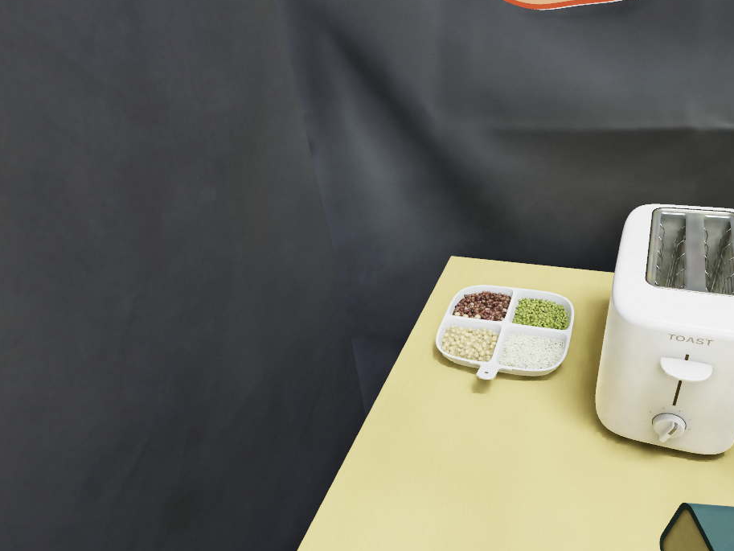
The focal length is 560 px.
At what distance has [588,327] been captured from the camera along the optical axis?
730 mm

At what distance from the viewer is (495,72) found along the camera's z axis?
2.630ft

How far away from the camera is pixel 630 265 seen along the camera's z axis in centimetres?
55.0

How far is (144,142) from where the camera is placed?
1.958 feet

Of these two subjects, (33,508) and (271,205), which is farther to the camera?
(271,205)

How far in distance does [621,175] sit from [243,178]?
529 millimetres

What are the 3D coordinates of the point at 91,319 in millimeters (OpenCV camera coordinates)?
(-278, 45, 555)

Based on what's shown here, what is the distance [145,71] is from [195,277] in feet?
0.781

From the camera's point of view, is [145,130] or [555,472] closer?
[555,472]

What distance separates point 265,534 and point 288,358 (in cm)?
30.5

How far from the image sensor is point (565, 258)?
915mm

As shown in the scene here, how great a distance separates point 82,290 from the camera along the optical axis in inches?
21.39

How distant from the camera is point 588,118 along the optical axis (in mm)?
781

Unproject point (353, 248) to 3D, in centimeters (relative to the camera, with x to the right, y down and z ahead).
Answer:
(-2.7, -5.3, 111.3)

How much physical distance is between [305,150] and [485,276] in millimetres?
338

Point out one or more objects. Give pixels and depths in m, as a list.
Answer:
- white compartment dish [464, 334]: 0.731 m
- white toaster [690, 392]: 0.502 m

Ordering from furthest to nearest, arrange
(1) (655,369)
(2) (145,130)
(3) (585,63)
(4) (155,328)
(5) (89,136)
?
(3) (585,63), (4) (155,328), (2) (145,130), (5) (89,136), (1) (655,369)

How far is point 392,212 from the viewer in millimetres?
1016
